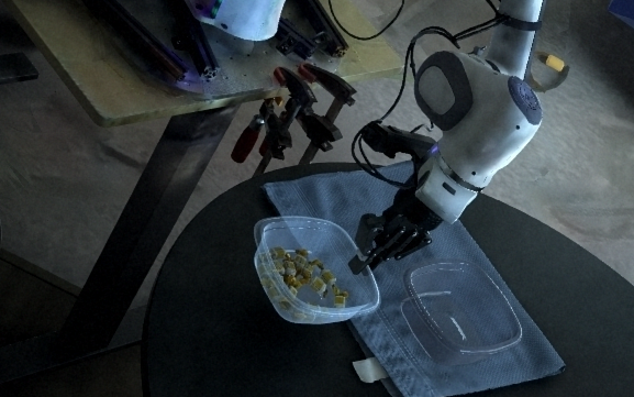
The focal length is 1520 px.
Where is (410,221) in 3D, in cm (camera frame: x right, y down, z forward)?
(12.6, 3.1, 204.2)

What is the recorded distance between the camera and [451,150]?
199.3 centimetres

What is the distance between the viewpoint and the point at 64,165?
10.705 feet

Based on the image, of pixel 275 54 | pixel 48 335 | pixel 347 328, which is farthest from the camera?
pixel 48 335

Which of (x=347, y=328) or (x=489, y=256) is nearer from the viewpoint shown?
(x=347, y=328)

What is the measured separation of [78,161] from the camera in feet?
10.804

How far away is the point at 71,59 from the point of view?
7.401 ft

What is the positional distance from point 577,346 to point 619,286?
0.211 m

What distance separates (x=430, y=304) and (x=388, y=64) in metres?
0.562

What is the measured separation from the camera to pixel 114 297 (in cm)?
279.2

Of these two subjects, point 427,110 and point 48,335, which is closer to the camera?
point 427,110

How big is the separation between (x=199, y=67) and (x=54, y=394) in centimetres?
78.7

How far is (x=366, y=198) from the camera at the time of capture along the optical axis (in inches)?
92.87

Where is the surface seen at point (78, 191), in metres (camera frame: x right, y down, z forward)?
(-0.507, -0.014, 3.224)

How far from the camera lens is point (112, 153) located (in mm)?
3361

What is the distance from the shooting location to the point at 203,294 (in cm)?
205.9

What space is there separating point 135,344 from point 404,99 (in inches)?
52.41
